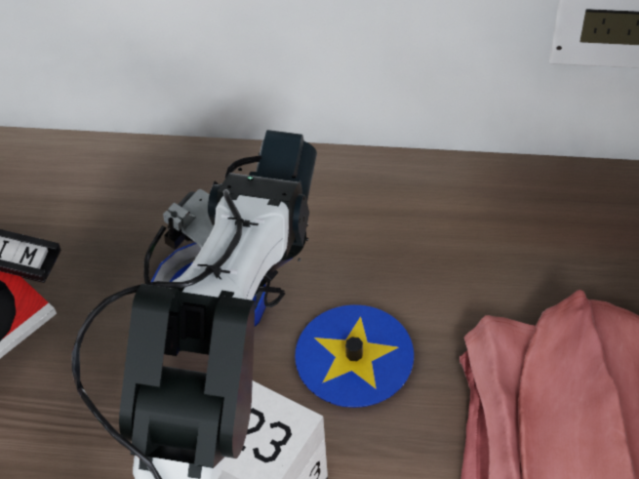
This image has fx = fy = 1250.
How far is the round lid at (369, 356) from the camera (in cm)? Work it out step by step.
Physical size ≈ 12.9 cm
Opposite edges: (295, 356), (413, 356)
Apparent size = 413 - 295 = 118 px
Depth = focal length × physical size / apparent size = 1250 × 12.9 / 118 = 136.7 cm
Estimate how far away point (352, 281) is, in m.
1.44
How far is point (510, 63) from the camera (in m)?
1.41
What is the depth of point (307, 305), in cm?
141.9
